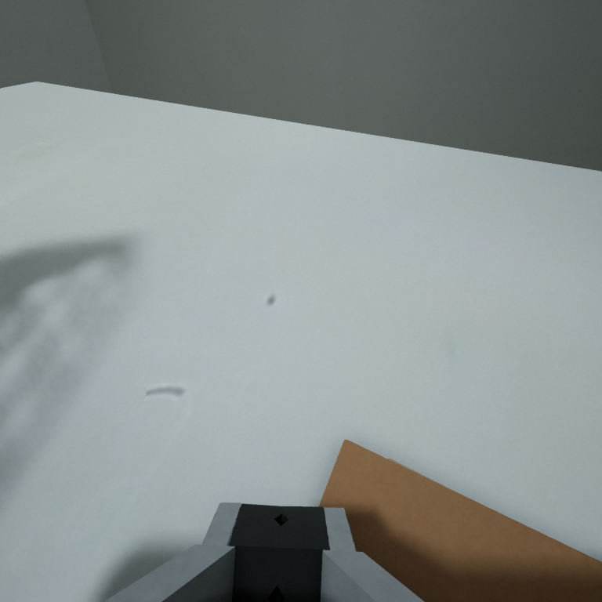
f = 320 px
Under 0.06 metres from the camera, the spot at column 447, row 458?
no
Which is farther from the spot the photo was taken from, the spot at column 240, row 340 or the spot at column 388, row 211?
the spot at column 388, row 211
At what distance from the camera does the spot at column 186, row 535 appear? [m]
0.126 metres
